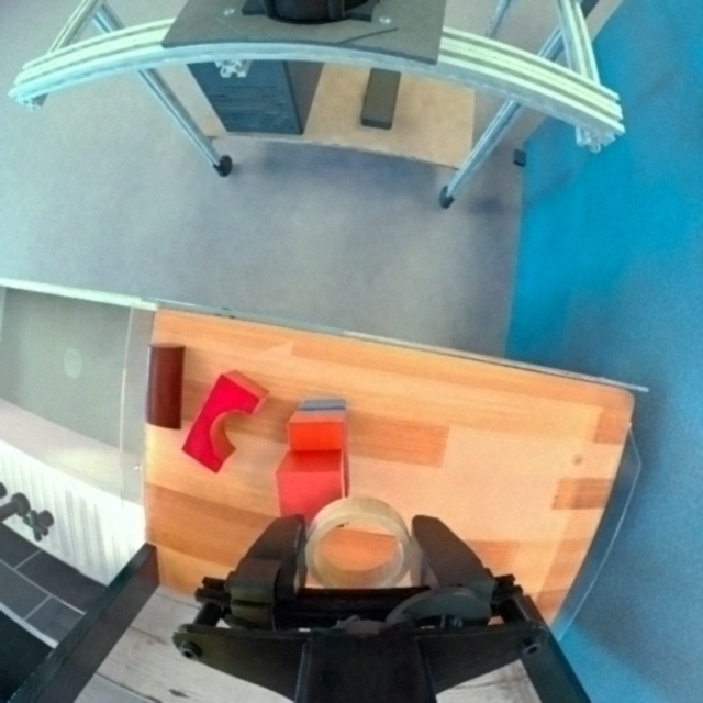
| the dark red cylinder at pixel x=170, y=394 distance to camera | 8.4 inches |
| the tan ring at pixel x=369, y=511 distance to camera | 4.7 inches |
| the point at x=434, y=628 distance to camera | 2.7 inches |
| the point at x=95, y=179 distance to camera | 29.6 inches |
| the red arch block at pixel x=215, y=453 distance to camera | 8.2 inches |
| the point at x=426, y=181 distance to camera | 29.9 inches |
